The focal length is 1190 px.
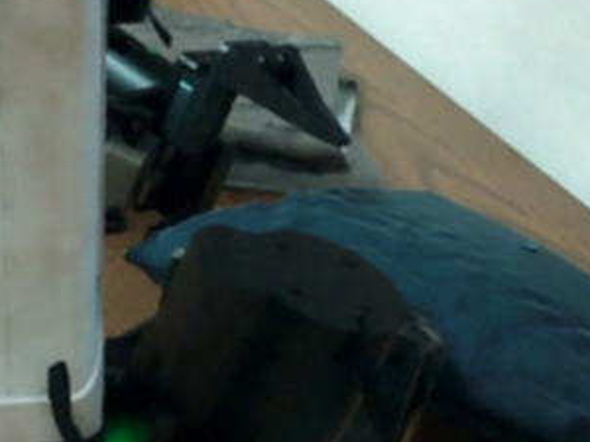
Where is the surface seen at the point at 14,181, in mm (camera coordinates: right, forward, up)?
(-74, 327, 10)

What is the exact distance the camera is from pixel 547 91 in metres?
1.023

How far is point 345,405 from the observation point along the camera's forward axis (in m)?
0.390

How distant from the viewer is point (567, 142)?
100.8 cm

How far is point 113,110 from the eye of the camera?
0.648 metres

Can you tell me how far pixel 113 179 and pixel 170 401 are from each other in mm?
277

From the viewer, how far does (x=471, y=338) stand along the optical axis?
0.566 m

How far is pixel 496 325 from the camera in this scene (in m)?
0.585

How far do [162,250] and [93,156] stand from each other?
11.94 inches

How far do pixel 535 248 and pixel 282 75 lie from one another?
0.607 feet

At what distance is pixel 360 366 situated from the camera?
36.8 cm

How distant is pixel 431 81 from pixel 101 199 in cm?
84.6

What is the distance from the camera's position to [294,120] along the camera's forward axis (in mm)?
674

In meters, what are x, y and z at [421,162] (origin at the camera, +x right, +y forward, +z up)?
(0.107, 1.007, 0.050)

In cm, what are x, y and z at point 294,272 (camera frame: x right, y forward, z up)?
(0.0, 38.7, -1.7)

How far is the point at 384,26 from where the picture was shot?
48.19 inches
